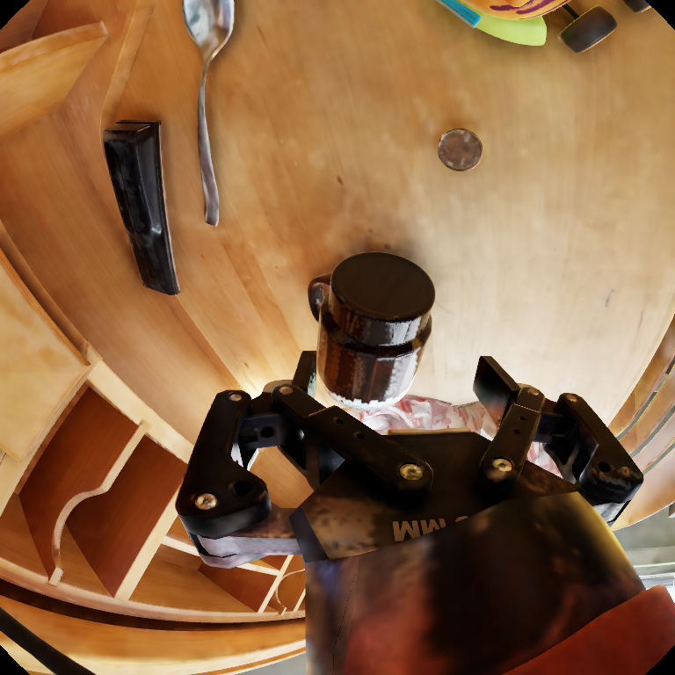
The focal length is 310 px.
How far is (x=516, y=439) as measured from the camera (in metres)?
0.080

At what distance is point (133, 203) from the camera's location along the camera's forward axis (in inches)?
8.48

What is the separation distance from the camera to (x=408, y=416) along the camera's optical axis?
308mm

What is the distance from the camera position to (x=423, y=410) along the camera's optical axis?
12.01 inches

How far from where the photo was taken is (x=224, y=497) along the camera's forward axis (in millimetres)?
65

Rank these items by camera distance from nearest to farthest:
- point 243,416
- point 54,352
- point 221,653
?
point 243,416, point 54,352, point 221,653

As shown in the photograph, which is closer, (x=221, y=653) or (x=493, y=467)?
(x=493, y=467)

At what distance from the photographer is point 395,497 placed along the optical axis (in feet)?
0.227

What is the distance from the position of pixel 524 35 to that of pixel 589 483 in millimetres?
162

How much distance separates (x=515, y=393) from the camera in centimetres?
12.1

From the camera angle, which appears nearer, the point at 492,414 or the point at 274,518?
the point at 274,518

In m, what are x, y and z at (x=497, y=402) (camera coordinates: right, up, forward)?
(0.075, -0.031, 0.132)

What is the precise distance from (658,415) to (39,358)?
58.7 cm

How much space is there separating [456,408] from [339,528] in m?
0.255

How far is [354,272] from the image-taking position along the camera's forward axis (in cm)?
17.9

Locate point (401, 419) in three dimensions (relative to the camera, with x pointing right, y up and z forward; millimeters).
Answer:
(70, -90, 333)

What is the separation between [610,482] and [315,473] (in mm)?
97
